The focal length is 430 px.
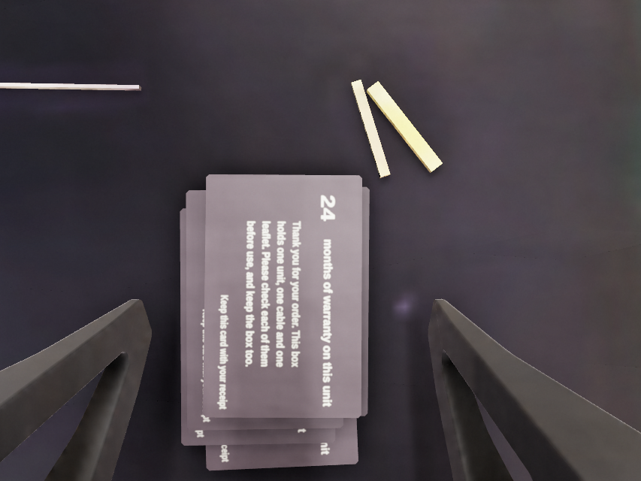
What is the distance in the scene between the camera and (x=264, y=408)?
0.144m

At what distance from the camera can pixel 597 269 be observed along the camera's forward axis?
157 mm

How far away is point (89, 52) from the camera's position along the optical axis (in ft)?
0.527

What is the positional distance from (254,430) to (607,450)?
0.114 m

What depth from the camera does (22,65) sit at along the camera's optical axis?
0.528 ft

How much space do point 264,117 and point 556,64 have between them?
111 mm

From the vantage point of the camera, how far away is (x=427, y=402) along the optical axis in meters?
0.156

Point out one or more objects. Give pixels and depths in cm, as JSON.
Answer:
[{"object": "thin pale strip", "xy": [110, 88], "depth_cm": 15.8}, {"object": "yellow scraps", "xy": [376, 92], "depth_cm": 15.7}]

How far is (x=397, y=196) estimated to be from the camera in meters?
0.158

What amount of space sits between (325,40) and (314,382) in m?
0.123

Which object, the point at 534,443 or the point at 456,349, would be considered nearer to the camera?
the point at 534,443

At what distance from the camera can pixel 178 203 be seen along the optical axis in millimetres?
159

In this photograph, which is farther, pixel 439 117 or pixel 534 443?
pixel 439 117

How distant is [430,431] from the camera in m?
0.156

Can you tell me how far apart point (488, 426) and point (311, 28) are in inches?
6.32

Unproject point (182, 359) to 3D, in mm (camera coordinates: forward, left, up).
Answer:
(149, 48, -41)

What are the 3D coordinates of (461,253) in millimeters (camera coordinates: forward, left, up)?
(158, -52, -5)

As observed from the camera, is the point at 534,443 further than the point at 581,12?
No
